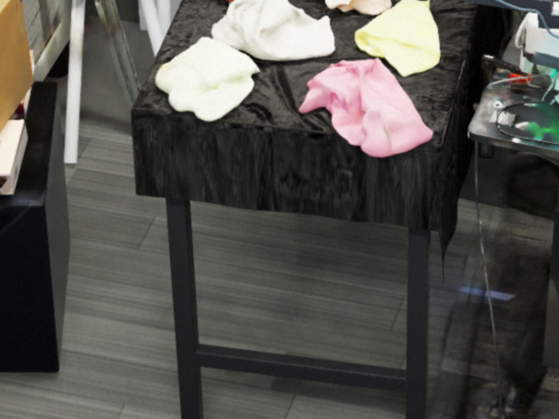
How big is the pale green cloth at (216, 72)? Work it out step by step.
Real size: about 18.0 cm
Edges: (171, 105), (244, 53)
Size in pixels = sqrt((244 - 171)^2 + (105 - 53)^2) = 90 px
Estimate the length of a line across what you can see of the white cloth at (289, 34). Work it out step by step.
Real size: about 22.4 cm
Edges: (228, 7), (330, 53)
Size in pixels = sqrt((330 - 228)^2 + (53 - 7)^2) = 112 px
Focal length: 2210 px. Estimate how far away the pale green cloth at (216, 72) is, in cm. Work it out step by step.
Distance = focal length * real size / size in pixels = 2210 * 18.0 / 90 = 442.0 cm
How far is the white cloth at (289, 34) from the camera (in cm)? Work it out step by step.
Distance = focal length * real size / size in pixels = 2210 * 22.4 / 112 = 442.0 cm
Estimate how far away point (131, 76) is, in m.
5.451
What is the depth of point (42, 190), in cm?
464.8
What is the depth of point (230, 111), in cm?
418.1
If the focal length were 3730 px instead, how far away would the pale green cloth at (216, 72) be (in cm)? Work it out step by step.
Distance = focal length * real size / size in pixels = 3730 * 18.0 / 90 = 746.0 cm
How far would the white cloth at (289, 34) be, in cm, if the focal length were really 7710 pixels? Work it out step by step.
Distance = focal length * real size / size in pixels = 7710 * 22.4 / 112 = 1542.0 cm
